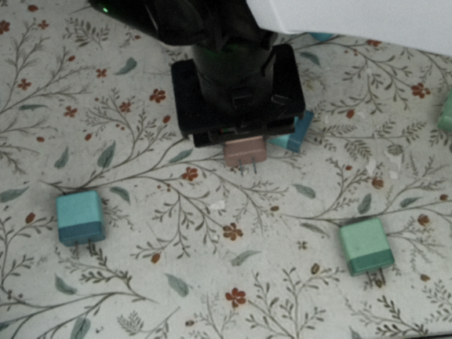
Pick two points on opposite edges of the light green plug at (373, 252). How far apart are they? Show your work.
True size ≈ 4.3 cm
Edge pixels: (346, 261), (389, 247)
Size in the image = √((389 - 346)² + (261 - 247)²) = 45 px
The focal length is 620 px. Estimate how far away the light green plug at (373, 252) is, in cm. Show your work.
Distance from the camera = focal length · true size / size in the image = 620 · 4.3 / 45 = 59.2 cm
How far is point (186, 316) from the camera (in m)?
0.585
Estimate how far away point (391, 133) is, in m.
0.647
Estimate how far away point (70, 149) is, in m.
0.647
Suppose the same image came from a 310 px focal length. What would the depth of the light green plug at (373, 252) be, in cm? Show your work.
Distance from the camera = focal length · true size / size in the image = 310 · 4.3 / 45 = 29.6 cm
